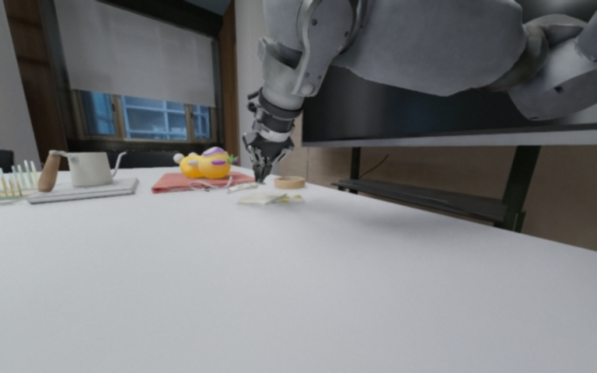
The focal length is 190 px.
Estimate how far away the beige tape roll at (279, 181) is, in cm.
58.8
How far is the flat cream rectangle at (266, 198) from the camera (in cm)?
41.2
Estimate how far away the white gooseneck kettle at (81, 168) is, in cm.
48.9
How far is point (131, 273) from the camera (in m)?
0.191
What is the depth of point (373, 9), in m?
0.199
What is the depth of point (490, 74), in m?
0.238
